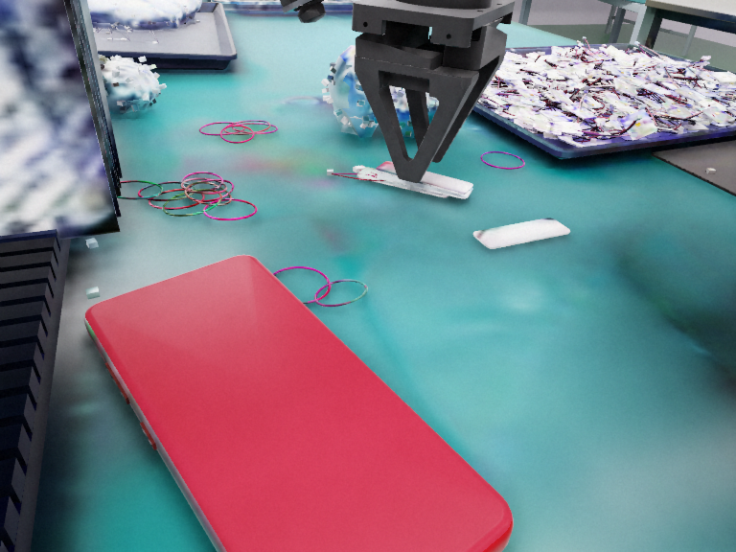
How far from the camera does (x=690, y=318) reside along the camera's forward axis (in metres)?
0.262

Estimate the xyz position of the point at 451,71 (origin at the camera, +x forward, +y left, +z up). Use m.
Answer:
(0.290, -0.045, 0.109)

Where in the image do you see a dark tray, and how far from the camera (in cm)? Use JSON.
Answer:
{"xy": [535, 139], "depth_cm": 42.1}

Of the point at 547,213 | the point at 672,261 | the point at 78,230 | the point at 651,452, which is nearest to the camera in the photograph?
the point at 651,452

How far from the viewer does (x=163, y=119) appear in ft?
1.494

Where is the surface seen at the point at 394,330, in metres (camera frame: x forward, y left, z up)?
(0.243, -0.012, -0.024)

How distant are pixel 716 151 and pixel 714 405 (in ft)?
1.075

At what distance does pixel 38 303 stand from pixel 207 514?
0.116 metres

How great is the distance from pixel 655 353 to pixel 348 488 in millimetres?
158

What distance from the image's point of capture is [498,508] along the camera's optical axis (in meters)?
0.155

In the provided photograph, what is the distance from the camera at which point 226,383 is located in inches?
7.53

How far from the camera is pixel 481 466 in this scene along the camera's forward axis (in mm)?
185

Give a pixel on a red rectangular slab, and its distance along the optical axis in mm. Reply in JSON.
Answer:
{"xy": [332, 448], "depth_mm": 170}

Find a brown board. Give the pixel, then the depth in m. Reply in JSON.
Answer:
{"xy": [713, 169], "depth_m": 0.414}

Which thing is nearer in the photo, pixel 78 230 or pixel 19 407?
pixel 19 407

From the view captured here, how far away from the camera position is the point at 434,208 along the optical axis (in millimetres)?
345

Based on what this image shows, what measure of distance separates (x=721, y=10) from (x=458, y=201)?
68.36 inches

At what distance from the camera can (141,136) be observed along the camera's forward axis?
1.378 ft

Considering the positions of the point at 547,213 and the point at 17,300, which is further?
the point at 547,213

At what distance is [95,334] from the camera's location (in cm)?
21.2
